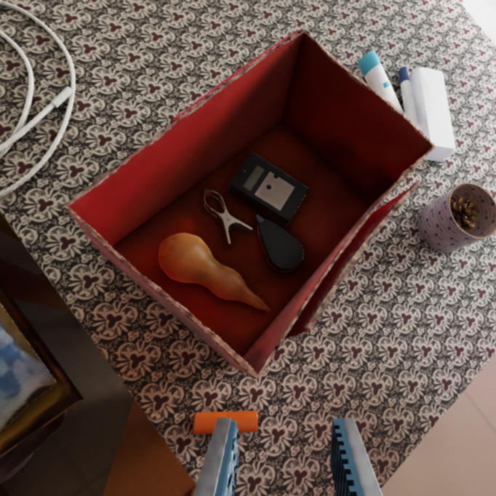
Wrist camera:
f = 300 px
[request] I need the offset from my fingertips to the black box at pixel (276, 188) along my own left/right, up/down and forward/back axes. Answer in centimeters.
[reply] left by 0.7, up by 10.9, forward by 27.5
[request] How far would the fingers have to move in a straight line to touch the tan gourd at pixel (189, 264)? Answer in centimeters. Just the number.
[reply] 20.8
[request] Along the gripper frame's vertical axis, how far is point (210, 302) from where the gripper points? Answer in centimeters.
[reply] down by 1.6
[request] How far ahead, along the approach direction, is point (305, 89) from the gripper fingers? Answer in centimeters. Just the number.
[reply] 29.1
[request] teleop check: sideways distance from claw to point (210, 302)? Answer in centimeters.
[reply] left by 8.0
